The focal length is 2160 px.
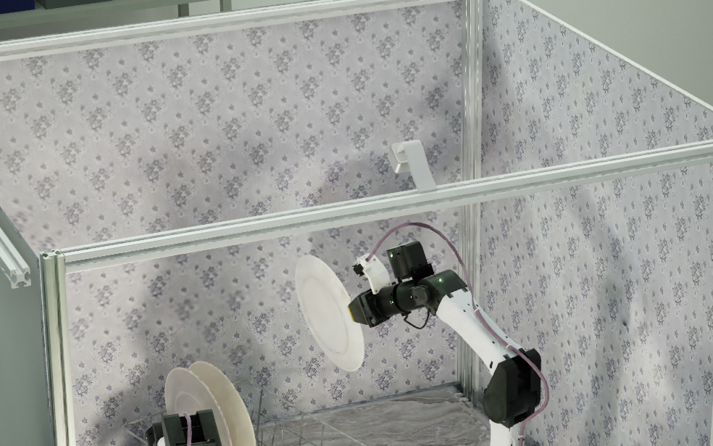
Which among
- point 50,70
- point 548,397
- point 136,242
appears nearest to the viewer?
point 136,242

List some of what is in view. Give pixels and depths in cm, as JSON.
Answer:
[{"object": "grey wire dish rack", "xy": [259, 413], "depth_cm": 460.6}, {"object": "plate", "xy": [330, 333], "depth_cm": 434.2}]

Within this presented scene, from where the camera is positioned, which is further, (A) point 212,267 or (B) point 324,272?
(A) point 212,267

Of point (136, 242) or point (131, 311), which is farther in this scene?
point (131, 311)

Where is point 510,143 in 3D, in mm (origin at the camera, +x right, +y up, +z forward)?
(324, 166, 4537)

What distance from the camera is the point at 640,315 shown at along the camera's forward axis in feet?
13.583

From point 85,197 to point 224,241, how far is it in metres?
1.112

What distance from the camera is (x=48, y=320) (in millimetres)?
3240

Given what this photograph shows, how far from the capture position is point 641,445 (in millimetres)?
4219

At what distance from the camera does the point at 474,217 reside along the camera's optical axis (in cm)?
471.6

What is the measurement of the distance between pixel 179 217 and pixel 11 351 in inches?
40.74

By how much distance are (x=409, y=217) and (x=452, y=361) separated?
385 mm

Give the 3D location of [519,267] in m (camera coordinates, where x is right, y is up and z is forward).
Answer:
(0.348, -0.096, 4.596)

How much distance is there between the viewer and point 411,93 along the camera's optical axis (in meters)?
4.584

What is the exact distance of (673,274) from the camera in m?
3.997

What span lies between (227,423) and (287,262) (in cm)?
40.1

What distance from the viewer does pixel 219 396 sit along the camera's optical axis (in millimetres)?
4396

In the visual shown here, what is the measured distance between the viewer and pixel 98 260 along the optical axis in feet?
10.652
